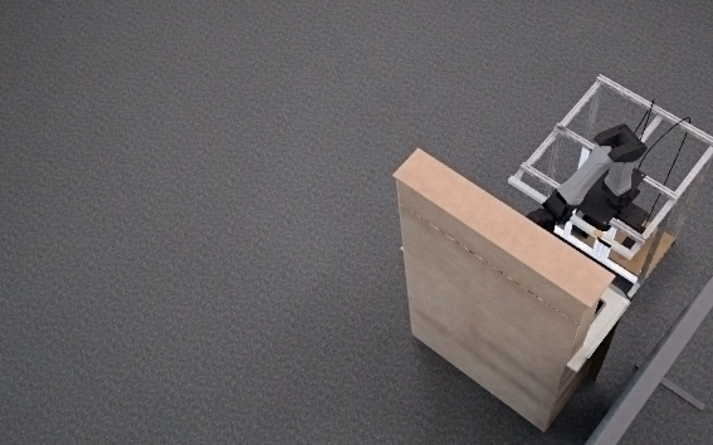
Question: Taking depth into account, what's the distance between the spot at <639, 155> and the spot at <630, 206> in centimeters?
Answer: 36 cm

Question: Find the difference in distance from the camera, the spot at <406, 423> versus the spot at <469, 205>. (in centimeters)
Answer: 86 cm

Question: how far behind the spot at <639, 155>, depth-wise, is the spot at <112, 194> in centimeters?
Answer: 137 cm

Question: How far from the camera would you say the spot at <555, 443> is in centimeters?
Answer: 311 cm

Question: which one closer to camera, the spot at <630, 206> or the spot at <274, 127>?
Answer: the spot at <630, 206>

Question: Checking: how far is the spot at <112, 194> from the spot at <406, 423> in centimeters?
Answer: 156 cm

